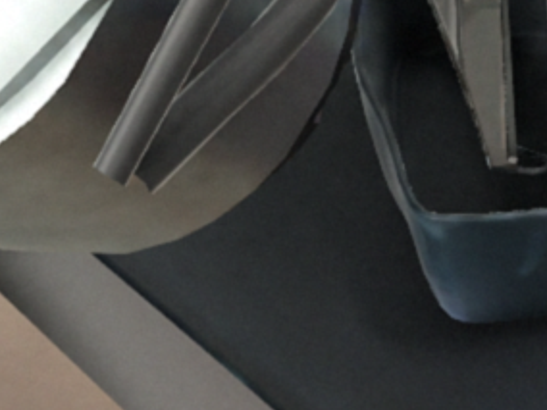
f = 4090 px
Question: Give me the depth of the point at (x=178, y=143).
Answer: Its depth is about 17in.

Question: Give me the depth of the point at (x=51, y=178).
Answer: Its depth is about 18in.

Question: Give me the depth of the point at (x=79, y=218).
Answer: Its depth is about 19in.

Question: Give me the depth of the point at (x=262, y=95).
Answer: Its depth is about 19in.

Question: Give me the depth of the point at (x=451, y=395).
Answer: Its depth is about 28in.

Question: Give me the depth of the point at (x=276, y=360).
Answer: Its depth is about 29in.

